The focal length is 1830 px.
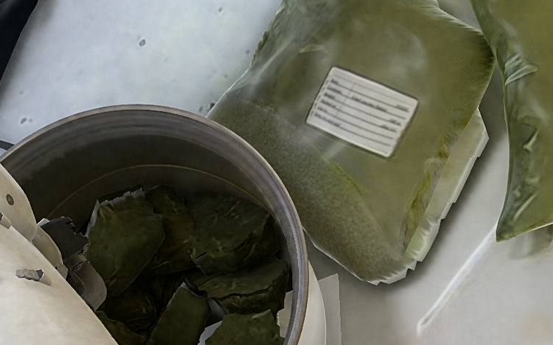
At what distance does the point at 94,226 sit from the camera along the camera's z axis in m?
1.139

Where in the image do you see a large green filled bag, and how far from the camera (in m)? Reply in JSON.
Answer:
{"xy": [359, 111], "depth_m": 1.137}

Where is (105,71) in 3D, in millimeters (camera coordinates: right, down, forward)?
(-119, -71, 1280)

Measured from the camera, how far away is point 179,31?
1.277m

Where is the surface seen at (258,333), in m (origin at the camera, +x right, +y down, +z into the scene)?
(-0.011, 0.099, 1.129)

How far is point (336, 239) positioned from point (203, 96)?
17.1cm

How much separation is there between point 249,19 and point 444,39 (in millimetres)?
178

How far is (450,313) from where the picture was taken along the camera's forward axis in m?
1.153

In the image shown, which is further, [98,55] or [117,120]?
[98,55]

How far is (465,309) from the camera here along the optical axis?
115.1cm

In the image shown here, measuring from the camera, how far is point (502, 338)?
1.138 meters

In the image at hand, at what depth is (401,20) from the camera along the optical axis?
3.771 feet

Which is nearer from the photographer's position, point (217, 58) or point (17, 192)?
point (17, 192)

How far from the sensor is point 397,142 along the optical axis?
1.132m

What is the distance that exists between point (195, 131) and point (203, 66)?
0.163 metres

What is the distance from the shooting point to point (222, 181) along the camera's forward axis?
3.819 feet

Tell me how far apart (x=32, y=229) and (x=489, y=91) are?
43.5 centimetres
